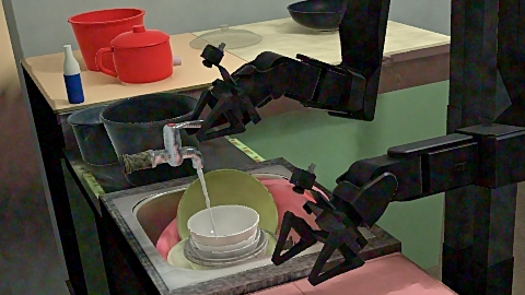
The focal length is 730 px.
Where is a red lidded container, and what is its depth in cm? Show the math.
Pixel: (143, 52)
Edge pixels: (107, 75), (169, 42)
Size in pixels = sqrt((169 - 107)^2 + (75 - 42)^2) = 70 px
Physical size: about 20.0 cm
Depth = focal length * physical size / size in pixels = 730 * 20.0 / 70 = 208.6 cm
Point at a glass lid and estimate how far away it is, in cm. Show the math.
Pixel: (233, 37)
Edge pixels: (197, 37), (261, 37)
Size in pixels = 261 - 197 = 64 px
Physical size: about 21.6 cm
Depth = focal length * physical size / size in pixels = 730 * 21.6 / 64 = 246.4 cm
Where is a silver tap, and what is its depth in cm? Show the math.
Pixel: (179, 153)
Edge pixels: (119, 159), (201, 153)
Size in pixels = sqrt((201 - 119)^2 + (159 - 153)^2) = 82 px
Physical size: about 13.7 cm
Depth = focal length * physical size / size in pixels = 730 * 13.7 / 82 = 122.0 cm
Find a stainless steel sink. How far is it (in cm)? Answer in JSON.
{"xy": [137, 214], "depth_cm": 147.1}
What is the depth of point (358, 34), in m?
1.483
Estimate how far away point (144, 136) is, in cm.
158.0
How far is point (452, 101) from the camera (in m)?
1.539
